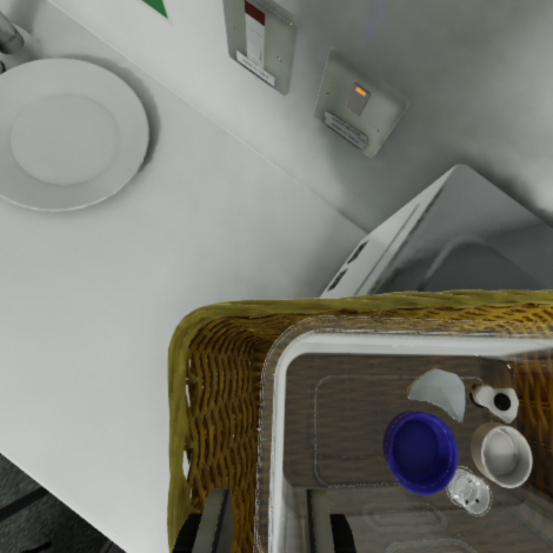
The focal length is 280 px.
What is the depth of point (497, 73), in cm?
19.9
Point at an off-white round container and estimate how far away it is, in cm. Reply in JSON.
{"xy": [493, 460], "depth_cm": 16.3}
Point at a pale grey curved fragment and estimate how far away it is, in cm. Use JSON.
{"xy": [453, 404], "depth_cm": 16.2}
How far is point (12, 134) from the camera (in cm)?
45.8
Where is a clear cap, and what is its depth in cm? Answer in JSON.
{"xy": [465, 497], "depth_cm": 15.4}
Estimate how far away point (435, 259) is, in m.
0.22
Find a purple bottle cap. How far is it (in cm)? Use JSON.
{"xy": [418, 465], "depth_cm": 15.6}
